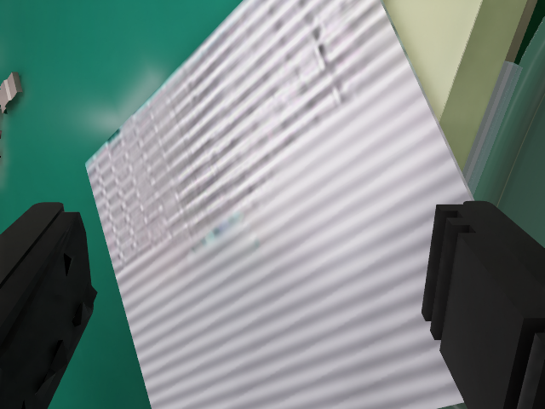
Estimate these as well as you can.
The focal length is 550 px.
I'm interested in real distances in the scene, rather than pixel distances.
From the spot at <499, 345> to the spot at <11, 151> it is 23.4 cm.
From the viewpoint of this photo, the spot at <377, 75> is 11.4 cm away.
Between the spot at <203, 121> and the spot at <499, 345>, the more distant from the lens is the spot at <203, 121>.
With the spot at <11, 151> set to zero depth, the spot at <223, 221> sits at -9.2 cm.
